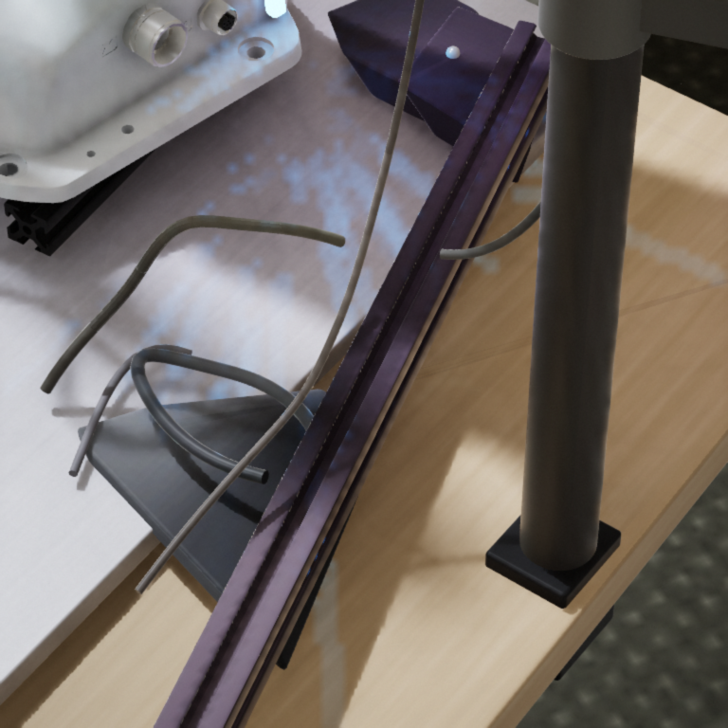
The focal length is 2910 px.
The camera is separated from point column 268, row 81 by 134 cm.
The distance from the camera to point column 341, row 692 is 116 cm.
The z-distance from the camera to point column 468, row 221 is 128 cm.
Seen from the camera, point column 609, row 511 lies at a depth of 123 cm.
Of point column 709, row 705 and point column 107, row 434, the more distant from the viewpoint is point column 709, row 705.
From the lens, point column 613, row 127 is about 102 cm away.
